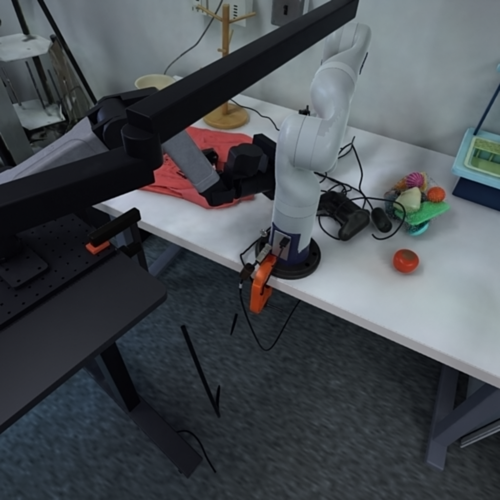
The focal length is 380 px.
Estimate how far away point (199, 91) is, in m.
0.238
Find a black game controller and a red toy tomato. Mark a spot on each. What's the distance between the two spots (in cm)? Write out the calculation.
Black game controller: pixel (358, 222), depth ≈ 94.0 cm
Red toy tomato: pixel (403, 259), depth ≈ 86.7 cm
Offset in the image plane ≈ 11.9 cm
Depth offset = 94.0 - 86.7 = 7.3 cm
Total distance = sqrt(offset in the image plane^2 + depth offset^2) = sqrt(11.9^2 + 7.3^2) = 14.0 cm
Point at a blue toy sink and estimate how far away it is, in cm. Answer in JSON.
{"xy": [471, 161], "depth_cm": 113.7}
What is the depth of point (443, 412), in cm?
143.8
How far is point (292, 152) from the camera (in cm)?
66.2
